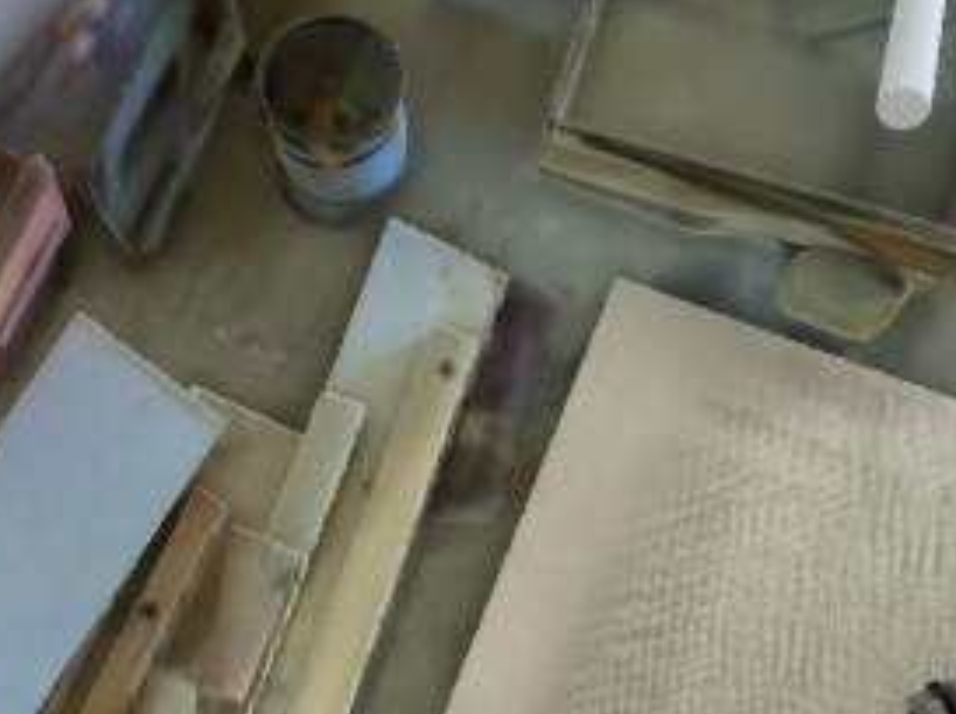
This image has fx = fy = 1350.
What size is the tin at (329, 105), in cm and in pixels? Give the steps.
Actual size ~ 11.2 cm
Opposite edges: (320, 11), (340, 206)
Size in pixels = sqrt((340 - 320)**2 + (206 - 11)**2) = 196 px
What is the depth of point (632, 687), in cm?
66.9
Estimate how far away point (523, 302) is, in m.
0.740
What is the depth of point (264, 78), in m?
0.703
